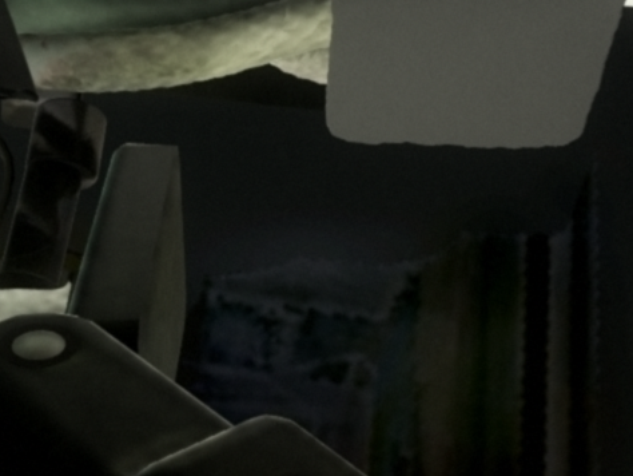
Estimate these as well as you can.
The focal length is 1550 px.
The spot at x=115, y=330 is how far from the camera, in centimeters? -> 12.6 cm
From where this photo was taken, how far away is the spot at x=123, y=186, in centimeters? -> 14.7 cm
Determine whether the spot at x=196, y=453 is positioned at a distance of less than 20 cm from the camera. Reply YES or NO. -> YES
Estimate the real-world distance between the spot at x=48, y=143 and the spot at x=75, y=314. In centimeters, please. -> 47.3 cm
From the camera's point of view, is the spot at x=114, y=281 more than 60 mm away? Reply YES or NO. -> YES
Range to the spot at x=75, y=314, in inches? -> 5.0 in
